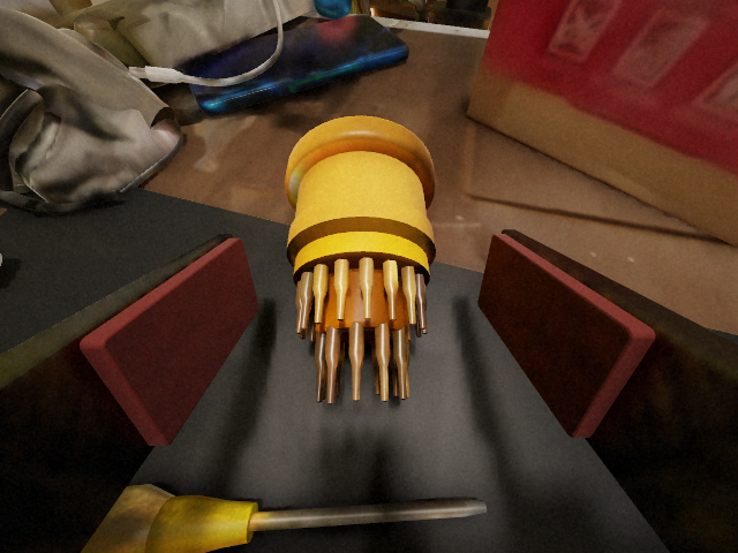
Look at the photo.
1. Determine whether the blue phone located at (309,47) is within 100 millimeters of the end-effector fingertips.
No
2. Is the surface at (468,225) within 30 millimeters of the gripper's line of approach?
No
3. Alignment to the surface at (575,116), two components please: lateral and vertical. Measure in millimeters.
105 millimeters to the right / 46 millimeters up
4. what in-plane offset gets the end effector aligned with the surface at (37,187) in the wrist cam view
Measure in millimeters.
149 millimeters to the left / 16 millimeters up
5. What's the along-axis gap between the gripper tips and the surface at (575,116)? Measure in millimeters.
83 millimeters
